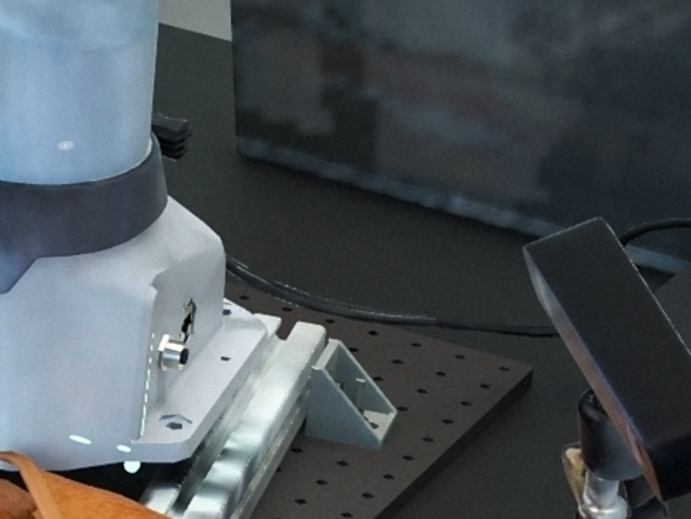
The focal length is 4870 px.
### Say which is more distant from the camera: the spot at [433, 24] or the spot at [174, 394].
The spot at [433, 24], by depth.

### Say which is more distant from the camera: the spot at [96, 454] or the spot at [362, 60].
The spot at [362, 60], by depth.

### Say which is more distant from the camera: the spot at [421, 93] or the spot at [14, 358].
The spot at [421, 93], by depth.

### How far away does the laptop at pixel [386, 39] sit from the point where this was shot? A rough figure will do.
2.7 metres.

